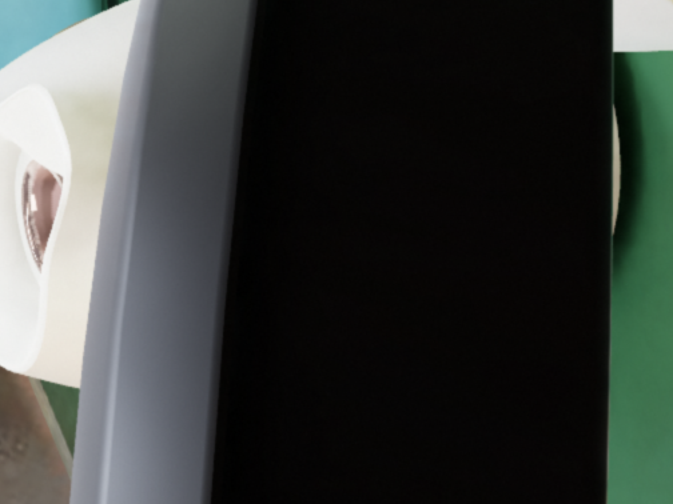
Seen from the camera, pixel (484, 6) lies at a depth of 3 inches.
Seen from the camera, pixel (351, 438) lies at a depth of 3 inches.
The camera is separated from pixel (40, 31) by 31 inches.
